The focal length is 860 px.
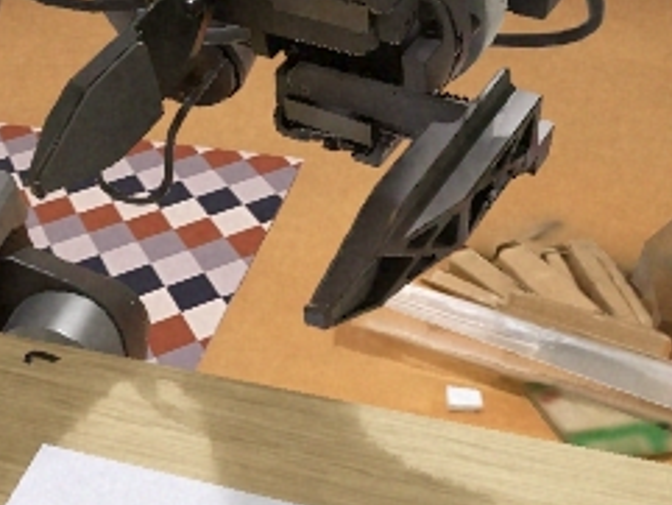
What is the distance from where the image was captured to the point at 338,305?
190mm

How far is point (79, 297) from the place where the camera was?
0.55 m

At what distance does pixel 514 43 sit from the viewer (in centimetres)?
32.4

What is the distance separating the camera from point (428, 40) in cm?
23.8

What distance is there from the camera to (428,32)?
0.787 ft

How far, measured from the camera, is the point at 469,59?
0.26m

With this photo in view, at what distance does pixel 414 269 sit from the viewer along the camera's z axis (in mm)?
205

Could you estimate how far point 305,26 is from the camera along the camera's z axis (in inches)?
9.53

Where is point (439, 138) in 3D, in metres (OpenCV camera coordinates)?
(0.021, -0.025, 0.203)

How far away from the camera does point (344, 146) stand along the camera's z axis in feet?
0.86
